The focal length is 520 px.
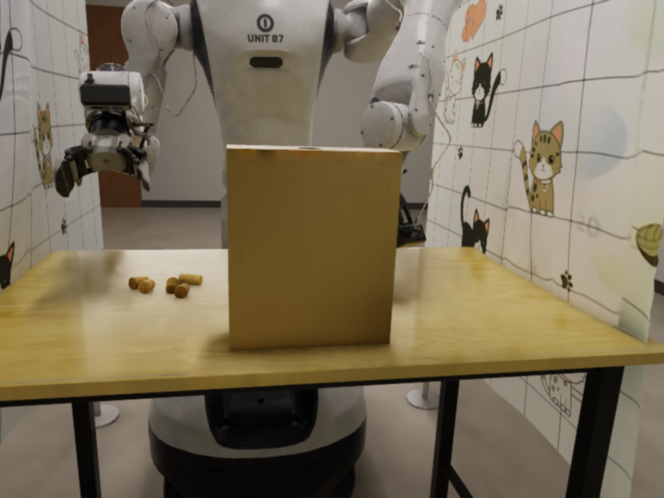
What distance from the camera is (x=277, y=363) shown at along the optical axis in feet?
2.189

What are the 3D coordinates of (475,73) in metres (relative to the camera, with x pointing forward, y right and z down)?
(1.328, 0.365, -0.449)

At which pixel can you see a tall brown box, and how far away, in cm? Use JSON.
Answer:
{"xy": [286, 224], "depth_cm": 66.7}

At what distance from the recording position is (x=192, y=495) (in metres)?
1.300

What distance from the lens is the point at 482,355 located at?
71.1cm

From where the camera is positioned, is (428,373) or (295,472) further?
(295,472)

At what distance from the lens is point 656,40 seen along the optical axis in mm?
748

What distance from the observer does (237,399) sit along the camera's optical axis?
1.485 metres

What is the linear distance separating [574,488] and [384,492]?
29.97 inches

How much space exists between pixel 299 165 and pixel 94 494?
1036mm

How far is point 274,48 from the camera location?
1077 millimetres

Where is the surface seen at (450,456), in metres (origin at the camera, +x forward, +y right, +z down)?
(1.385, 0.314, 0.551)

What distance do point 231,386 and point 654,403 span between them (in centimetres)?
203.1

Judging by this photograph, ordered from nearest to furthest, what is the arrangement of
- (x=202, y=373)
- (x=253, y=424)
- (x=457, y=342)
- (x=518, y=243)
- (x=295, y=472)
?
(x=202, y=373) → (x=457, y=342) → (x=518, y=243) → (x=295, y=472) → (x=253, y=424)

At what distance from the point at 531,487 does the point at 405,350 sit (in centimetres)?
112.3

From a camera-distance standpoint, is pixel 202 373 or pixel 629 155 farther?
pixel 629 155

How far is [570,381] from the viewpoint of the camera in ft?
3.121

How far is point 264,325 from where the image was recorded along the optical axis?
2.282 feet
